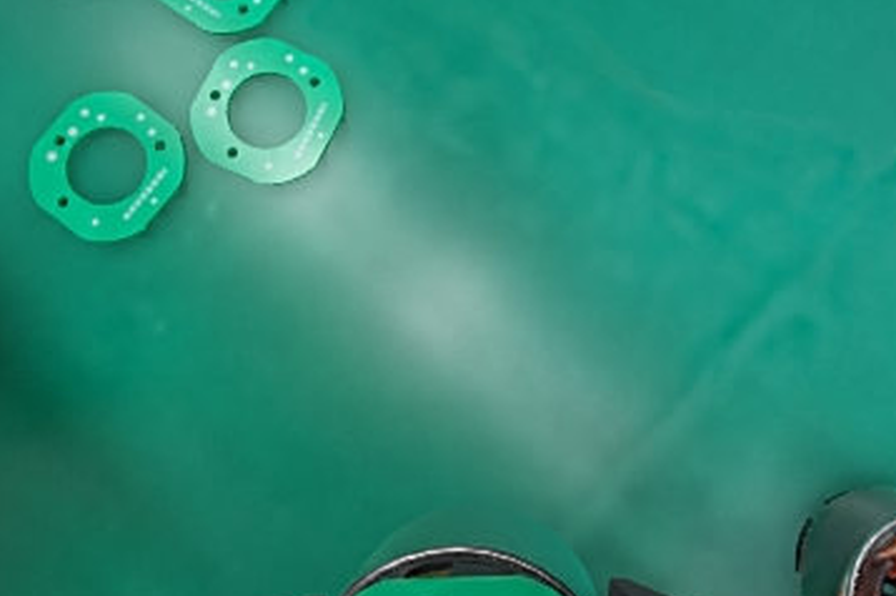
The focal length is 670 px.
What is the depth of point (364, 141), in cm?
19.7
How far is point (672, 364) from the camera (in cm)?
19.0
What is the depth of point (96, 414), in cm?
18.6
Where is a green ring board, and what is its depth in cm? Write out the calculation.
Location: (41, 169)
Endpoints: (61, 222), (152, 111)
Size in pixels = √((152 − 61)² + (222 − 111)²) = 144 px
Real size ≈ 4.0 cm
Distance = focal length × real size / size in pixels = 670 × 4.0 / 144 = 18.6 cm
